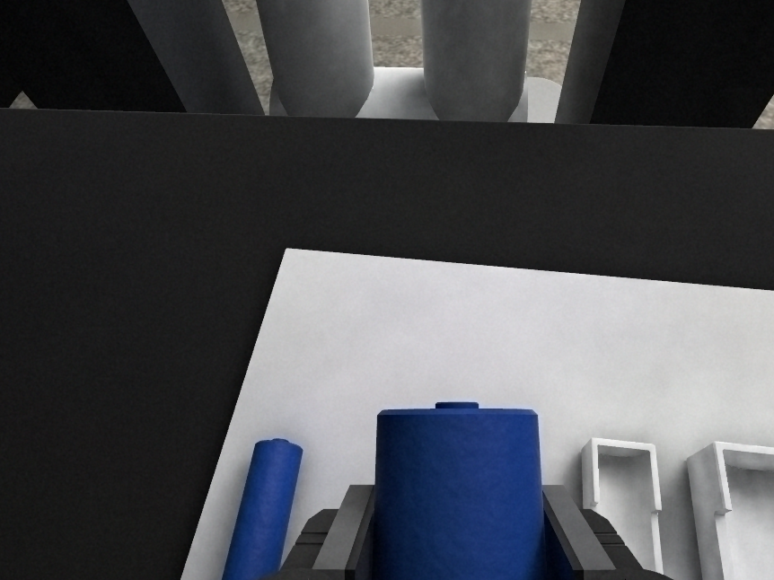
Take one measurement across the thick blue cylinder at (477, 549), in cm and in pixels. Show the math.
True size: about 3.1 cm
Opposite edges: (372, 549), (545, 549)
Size in pixels = 545 - 372 = 173 px
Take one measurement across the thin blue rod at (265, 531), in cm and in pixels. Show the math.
True size: about 1.4 cm
Opposite edges: (235, 524), (285, 536)
Size in pixels = sqrt((285 - 235)^2 + (536 - 524)^2) = 51 px
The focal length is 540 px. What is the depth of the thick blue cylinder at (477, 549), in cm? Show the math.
Depth = focal length * true size / size in pixels = 540 * 3.1 / 173 = 9.7 cm
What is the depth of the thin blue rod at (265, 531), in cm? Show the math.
Depth = focal length * true size / size in pixels = 540 * 1.4 / 51 = 14.8 cm
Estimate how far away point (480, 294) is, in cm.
20.0
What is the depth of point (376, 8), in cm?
156.3
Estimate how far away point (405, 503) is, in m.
0.09
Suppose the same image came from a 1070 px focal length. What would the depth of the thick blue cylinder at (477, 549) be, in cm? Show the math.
Depth = focal length * true size / size in pixels = 1070 * 3.1 / 173 = 19.2 cm
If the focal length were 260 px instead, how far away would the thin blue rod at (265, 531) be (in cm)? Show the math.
Depth = focal length * true size / size in pixels = 260 * 1.4 / 51 = 7.1 cm
